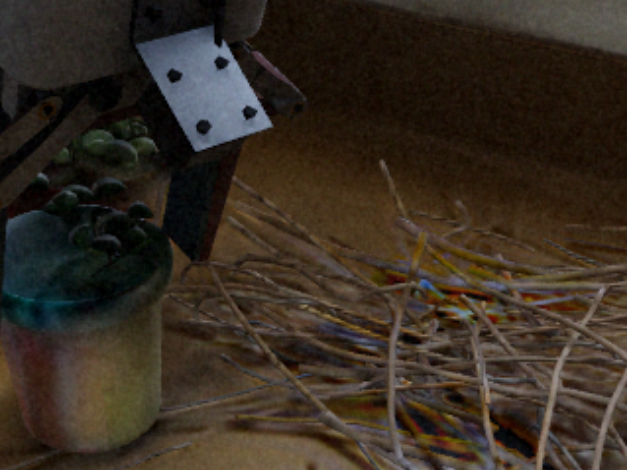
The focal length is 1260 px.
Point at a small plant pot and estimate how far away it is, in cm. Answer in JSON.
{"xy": [83, 323], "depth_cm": 41.9}
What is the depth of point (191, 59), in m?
0.350
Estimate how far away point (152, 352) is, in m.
0.456
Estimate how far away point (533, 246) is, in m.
0.621
